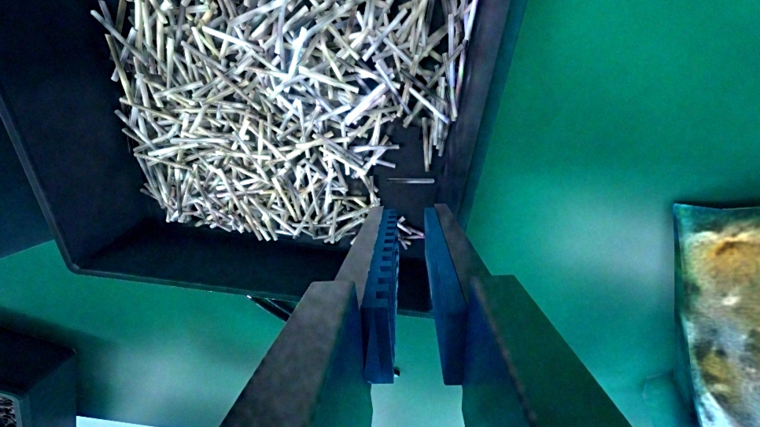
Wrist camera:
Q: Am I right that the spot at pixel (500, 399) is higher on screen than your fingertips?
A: no
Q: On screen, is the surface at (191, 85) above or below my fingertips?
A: above
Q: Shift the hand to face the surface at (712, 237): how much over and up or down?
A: right by 6.5 inches, down by 1.0 inches
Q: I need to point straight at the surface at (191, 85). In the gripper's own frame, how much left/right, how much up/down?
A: left by 3.7 inches, up by 1.8 inches
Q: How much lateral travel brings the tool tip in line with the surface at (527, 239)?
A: right by 2.8 inches
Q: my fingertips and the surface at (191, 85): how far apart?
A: 4.7 inches
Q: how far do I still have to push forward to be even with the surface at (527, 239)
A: 2.7 inches
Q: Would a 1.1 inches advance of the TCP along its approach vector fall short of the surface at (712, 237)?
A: yes
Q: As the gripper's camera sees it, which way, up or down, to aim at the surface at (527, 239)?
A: down
